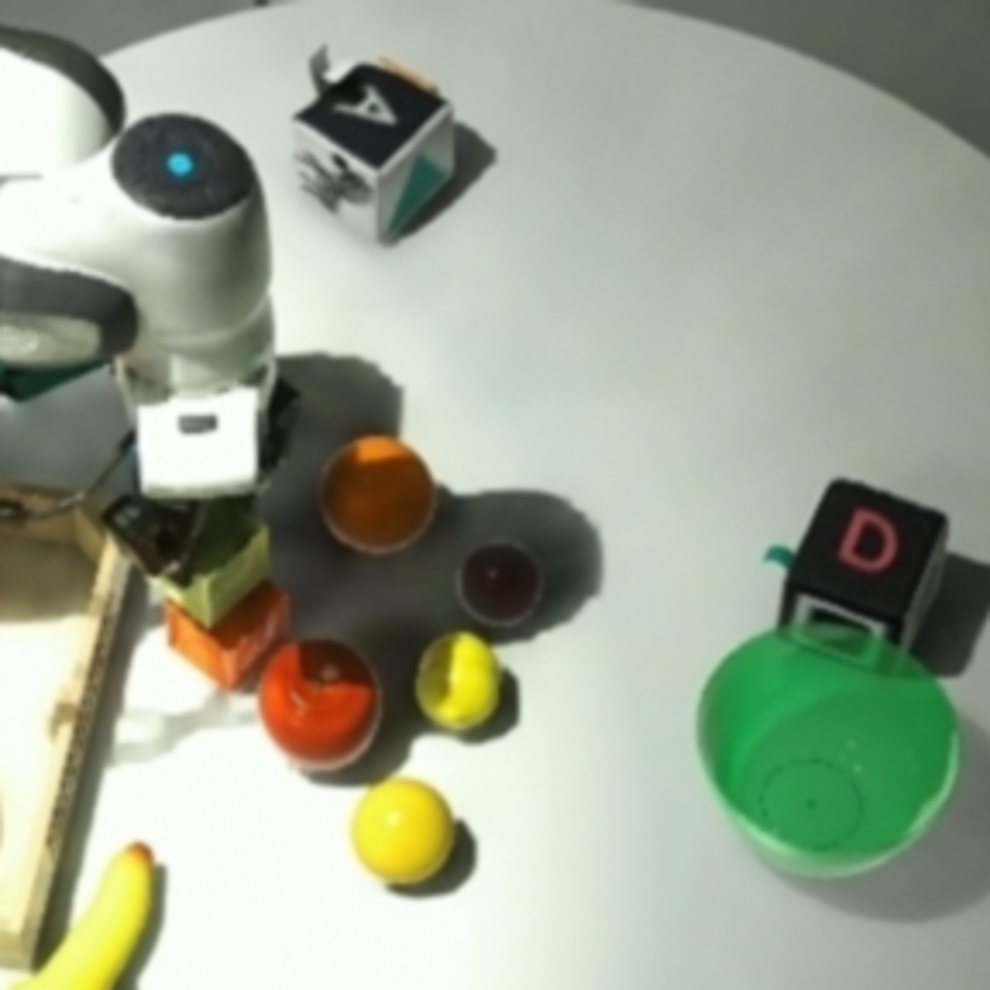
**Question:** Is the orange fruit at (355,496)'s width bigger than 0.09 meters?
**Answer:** No.

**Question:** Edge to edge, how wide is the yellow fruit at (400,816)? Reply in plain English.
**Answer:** Best guess: 0.06 meters.

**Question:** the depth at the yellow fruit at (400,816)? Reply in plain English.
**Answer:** Roughly 1.79 meters.

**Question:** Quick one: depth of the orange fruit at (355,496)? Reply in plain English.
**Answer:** Close to 1.90 meters.

